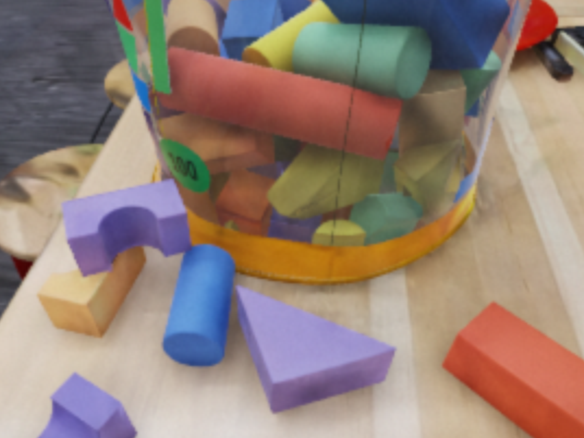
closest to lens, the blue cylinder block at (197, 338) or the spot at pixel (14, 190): the blue cylinder block at (197, 338)
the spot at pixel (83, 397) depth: 9.4 in
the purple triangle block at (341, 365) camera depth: 10.4 in
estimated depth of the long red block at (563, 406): 10.0 in
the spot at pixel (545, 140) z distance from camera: 19.9 in
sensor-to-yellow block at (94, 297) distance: 11.7 in
